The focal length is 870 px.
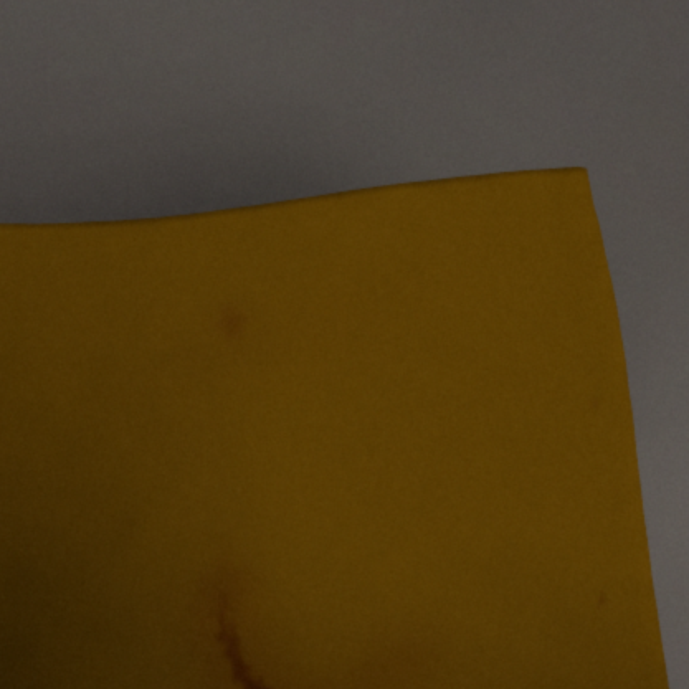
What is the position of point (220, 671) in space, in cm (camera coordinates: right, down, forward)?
(-1.6, 4.2, 11.1)

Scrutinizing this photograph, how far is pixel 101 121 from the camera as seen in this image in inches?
9.60

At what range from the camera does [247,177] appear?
0.240 meters

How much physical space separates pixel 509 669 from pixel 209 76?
18.9cm

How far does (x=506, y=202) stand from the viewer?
12.3 centimetres

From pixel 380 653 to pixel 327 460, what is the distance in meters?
0.025

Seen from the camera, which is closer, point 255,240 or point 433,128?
point 255,240

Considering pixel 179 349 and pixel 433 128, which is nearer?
pixel 179 349

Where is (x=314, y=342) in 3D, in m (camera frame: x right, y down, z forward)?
(-0.004, 0.000, 0.119)

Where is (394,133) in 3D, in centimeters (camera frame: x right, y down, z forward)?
(1.4, -5.9, 24.2)

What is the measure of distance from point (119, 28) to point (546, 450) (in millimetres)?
194

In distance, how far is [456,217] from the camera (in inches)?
4.82

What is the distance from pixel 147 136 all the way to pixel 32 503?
0.496 feet

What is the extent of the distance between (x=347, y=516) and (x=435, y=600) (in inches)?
0.60

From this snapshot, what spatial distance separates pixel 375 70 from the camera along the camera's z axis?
24.5 centimetres

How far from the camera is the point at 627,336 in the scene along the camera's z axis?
0.755 ft

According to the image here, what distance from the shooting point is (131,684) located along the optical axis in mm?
111

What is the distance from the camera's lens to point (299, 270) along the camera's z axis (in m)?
0.121

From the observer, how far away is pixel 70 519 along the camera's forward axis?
115 mm

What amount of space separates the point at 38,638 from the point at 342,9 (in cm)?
19.6

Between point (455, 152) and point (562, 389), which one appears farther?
point (455, 152)
